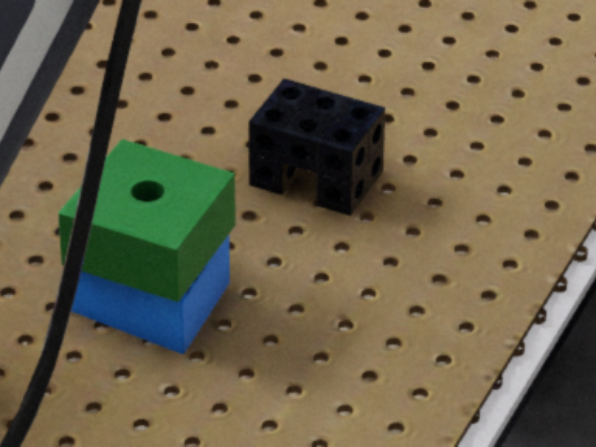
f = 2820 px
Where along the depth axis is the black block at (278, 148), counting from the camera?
4.5 ft

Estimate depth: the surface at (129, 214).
4.2 ft

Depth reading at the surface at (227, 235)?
4.3 ft

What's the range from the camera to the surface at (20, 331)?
4.3 ft

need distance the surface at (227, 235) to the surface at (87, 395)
0.3 ft

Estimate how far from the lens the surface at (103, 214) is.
4.2 ft

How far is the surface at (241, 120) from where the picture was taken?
4.7 ft

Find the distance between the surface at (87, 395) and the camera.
4.2 ft

